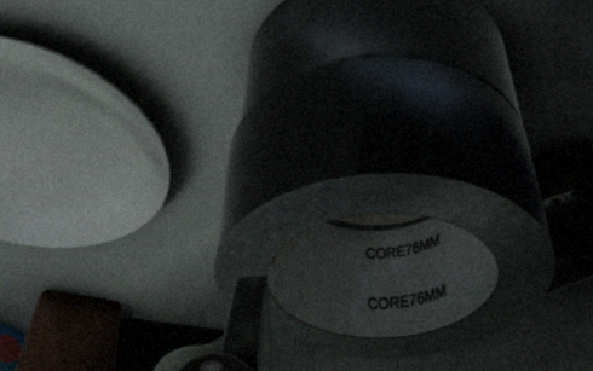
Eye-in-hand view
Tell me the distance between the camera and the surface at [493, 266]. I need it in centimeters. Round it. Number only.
24
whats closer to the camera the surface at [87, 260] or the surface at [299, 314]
surface at [299, 314]
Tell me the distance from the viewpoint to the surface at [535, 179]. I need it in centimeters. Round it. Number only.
23
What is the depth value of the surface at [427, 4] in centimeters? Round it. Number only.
25
